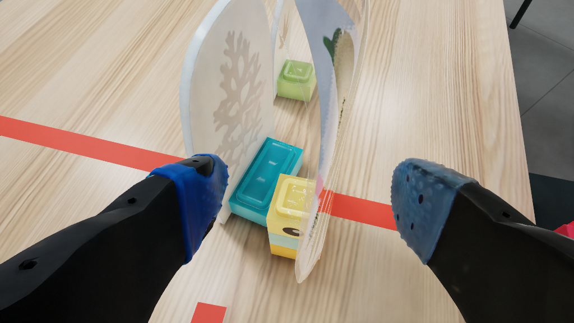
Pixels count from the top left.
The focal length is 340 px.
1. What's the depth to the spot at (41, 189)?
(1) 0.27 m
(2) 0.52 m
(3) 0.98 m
(1)
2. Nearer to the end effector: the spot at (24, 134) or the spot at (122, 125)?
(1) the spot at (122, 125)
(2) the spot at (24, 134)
(1)
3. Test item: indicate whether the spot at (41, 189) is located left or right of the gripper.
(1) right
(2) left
(2)
